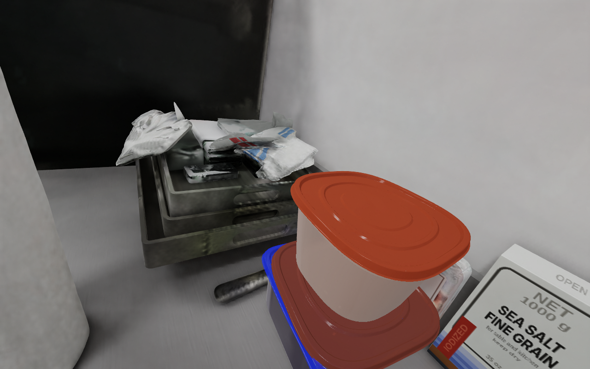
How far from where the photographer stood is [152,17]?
0.539m

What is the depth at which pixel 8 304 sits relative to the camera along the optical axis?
0.541 ft

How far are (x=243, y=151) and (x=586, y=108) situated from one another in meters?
0.433

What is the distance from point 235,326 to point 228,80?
24.65 inches

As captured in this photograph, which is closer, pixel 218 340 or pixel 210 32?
pixel 218 340

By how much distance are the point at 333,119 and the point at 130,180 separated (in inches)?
18.81

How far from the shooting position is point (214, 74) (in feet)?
2.165

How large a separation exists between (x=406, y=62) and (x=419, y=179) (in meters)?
0.182

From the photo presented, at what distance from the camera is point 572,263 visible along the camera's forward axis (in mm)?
247

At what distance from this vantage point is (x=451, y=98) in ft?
1.065

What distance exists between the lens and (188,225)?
1.101 feet

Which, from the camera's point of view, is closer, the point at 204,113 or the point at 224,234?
the point at 224,234

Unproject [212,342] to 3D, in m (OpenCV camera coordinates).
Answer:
(-0.095, 0.182, 0.275)

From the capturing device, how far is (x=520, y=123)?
270 millimetres

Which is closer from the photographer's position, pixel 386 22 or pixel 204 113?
pixel 386 22

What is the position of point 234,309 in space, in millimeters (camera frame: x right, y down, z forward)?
(-80, 165, 316)

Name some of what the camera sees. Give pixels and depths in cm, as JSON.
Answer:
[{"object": "dark utensil", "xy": [252, 279], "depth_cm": 34.4}, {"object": "stacked grey trays", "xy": [199, 246], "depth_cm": 31.4}, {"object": "white packet", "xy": [268, 161], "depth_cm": 44.9}]

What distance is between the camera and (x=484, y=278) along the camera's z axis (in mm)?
251
